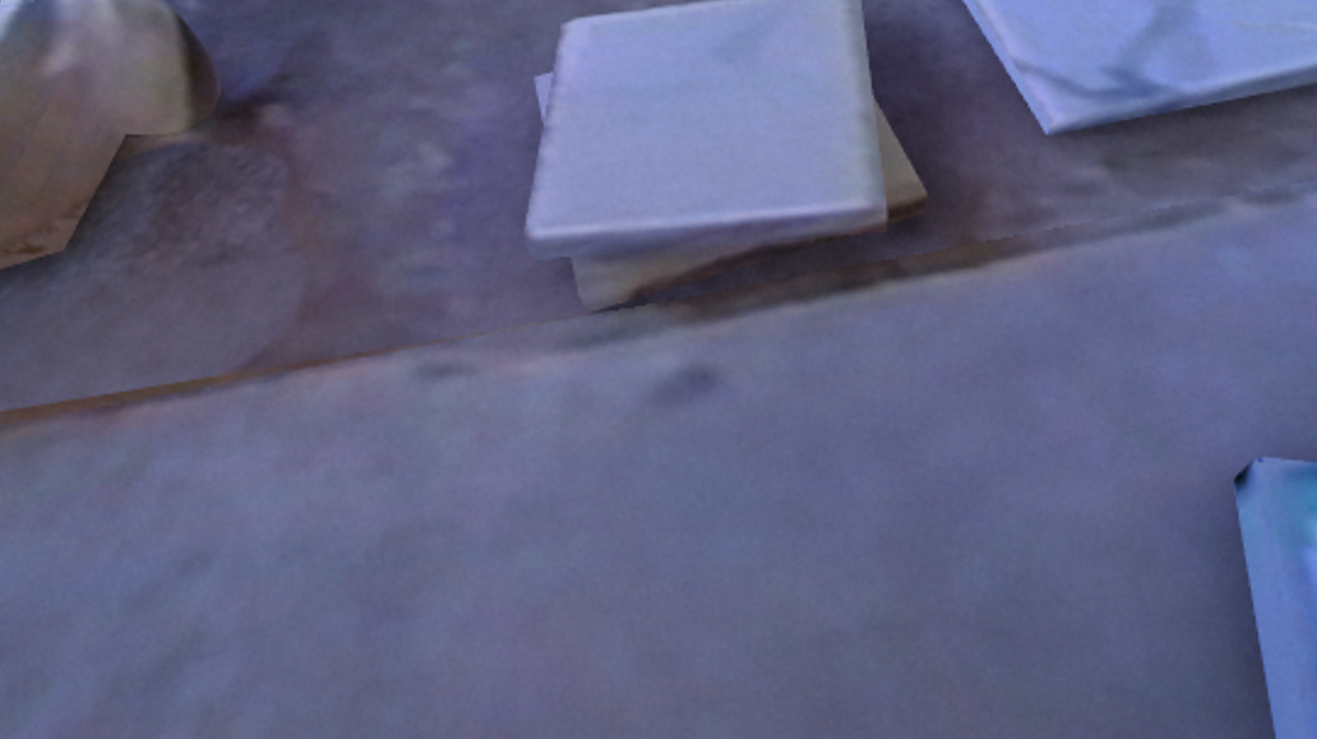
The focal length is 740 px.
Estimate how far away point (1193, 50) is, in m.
0.224
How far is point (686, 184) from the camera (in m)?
0.210
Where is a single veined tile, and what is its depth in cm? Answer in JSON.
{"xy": [1286, 11], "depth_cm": 22.7}
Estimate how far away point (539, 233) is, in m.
0.209
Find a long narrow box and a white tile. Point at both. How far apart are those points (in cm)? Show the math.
Long narrow box: pixel (1315, 583), depth: about 13.0 cm
White tile: pixel (784, 121), depth: about 21.8 cm
Difference in the image plane: about 13.4 cm
Depth difference = 21.8 - 13.0 = 8.8 cm
Straight-line distance = sqrt(difference in the image plane^2 + depth difference^2) = sqrt(13.4^2 + 8.8^2) = 16.0 cm
